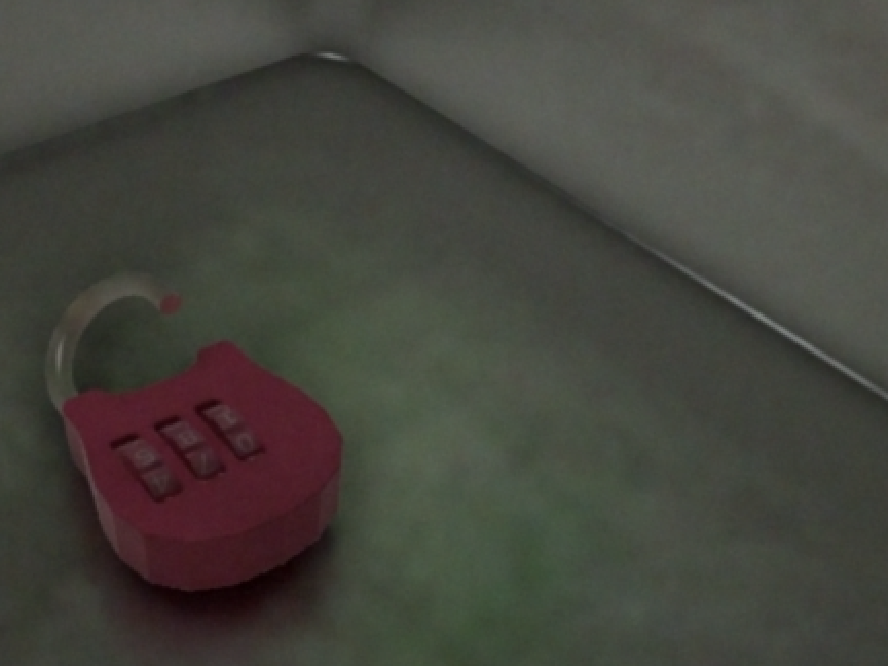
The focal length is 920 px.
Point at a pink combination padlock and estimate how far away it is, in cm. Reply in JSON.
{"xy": [179, 504], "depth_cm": 11.0}
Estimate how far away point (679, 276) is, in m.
0.191
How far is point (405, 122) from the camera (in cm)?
20.5
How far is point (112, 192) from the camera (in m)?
0.165
